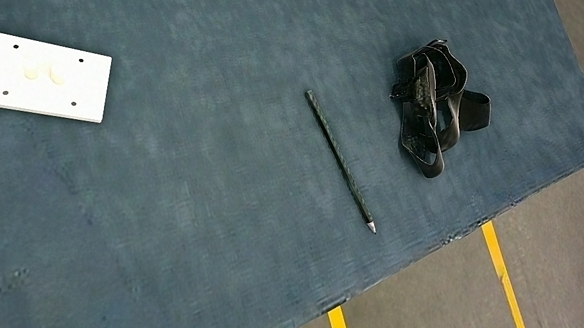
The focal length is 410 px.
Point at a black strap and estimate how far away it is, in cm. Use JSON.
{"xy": [443, 72], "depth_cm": 53.5}
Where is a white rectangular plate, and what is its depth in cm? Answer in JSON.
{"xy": [8, 59], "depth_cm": 32.8}
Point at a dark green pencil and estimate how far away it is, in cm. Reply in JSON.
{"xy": [323, 125], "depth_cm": 45.4}
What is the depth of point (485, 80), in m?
0.611
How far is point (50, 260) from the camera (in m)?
0.319
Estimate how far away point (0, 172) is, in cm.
31.8
